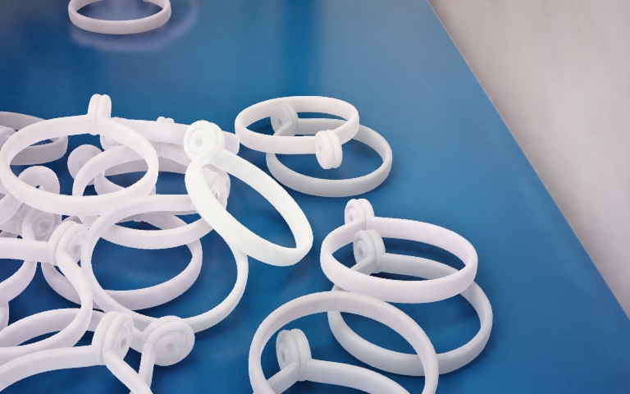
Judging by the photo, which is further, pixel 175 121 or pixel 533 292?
pixel 175 121

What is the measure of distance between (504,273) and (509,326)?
0.025m

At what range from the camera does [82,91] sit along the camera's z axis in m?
0.373

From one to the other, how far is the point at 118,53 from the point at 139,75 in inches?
0.98

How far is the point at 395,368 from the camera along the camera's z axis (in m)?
0.237

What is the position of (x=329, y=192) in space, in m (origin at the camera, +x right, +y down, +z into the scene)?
(0.005, -0.002, 0.311)

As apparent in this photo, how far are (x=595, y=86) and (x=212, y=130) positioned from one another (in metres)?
0.123

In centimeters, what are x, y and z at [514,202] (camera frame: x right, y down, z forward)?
(6.8, 0.2, 31.7)

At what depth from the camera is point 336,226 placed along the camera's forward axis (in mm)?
298

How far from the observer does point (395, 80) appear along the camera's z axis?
40.1 centimetres

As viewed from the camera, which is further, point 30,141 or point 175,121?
point 175,121

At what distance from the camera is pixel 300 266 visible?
27.8cm

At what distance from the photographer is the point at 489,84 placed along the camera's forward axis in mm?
410

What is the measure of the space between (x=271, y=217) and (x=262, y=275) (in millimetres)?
32

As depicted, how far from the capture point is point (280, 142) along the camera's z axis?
31.6 cm

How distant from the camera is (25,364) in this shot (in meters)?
0.213

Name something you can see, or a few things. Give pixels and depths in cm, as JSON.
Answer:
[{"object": "closed white ring", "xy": [57, 205], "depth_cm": 25.8}, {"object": "white plastic ring", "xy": [422, 348], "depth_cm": 22.6}]

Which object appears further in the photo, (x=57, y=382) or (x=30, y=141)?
(x=30, y=141)
